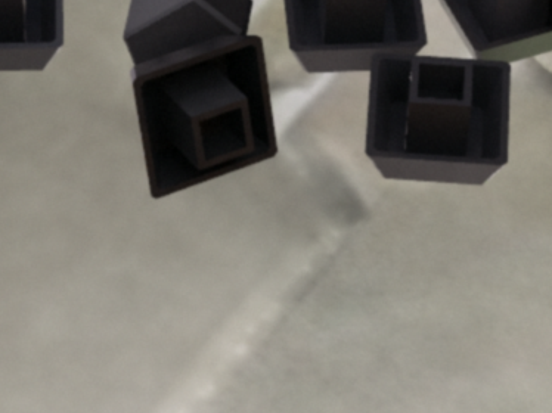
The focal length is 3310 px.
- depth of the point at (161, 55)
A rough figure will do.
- 0.43 meters
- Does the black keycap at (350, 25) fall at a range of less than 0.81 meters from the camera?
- Yes
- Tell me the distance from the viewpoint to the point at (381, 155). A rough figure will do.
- 0.42 meters
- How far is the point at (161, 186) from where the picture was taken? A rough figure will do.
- 0.42 meters
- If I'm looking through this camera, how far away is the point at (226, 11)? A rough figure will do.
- 0.42 meters
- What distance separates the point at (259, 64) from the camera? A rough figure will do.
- 0.42 meters
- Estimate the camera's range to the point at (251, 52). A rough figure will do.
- 0.42 meters
